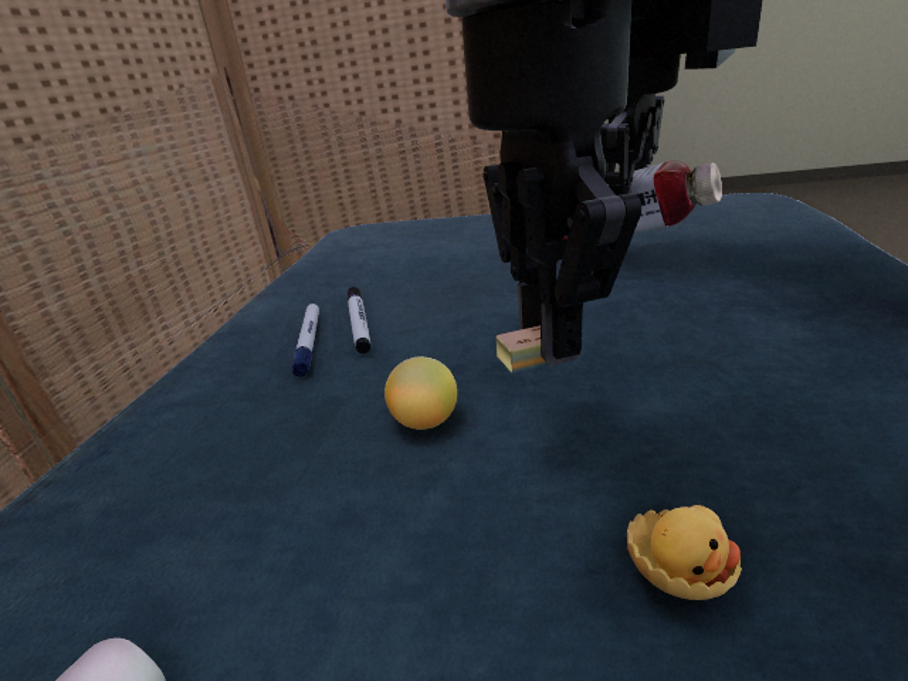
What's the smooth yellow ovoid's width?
about 4.8 centimetres
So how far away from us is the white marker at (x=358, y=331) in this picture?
about 49.9 centimetres
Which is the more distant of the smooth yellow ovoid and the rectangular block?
the smooth yellow ovoid
